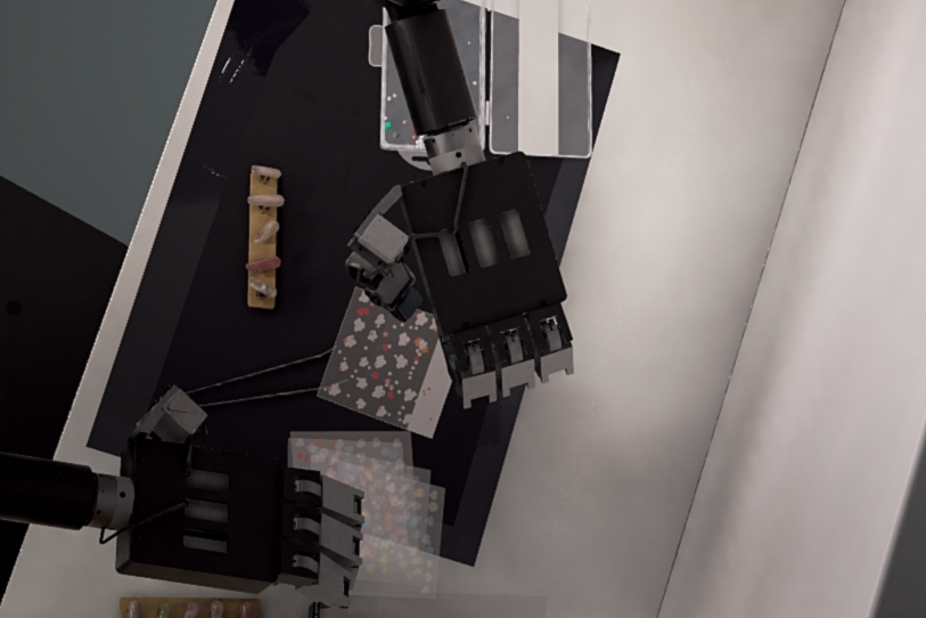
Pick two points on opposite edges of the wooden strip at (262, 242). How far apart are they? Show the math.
Actual span ~ 11.5 cm
Endpoints: (258, 307), (268, 167)
Apparent span = sqrt((268 - 258)**2 + (307 - 167)**2) = 140 px
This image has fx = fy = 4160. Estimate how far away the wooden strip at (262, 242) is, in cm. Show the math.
Depth = focal length * actual span / apparent span = 4160 * 11.5 / 140 = 341.7 cm
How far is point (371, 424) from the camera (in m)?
3.41
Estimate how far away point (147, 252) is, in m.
3.40
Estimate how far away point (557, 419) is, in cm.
343.8
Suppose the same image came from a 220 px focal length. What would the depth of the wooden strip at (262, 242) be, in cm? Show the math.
Depth = focal length * actual span / apparent span = 220 * 11.5 / 140 = 18.1 cm
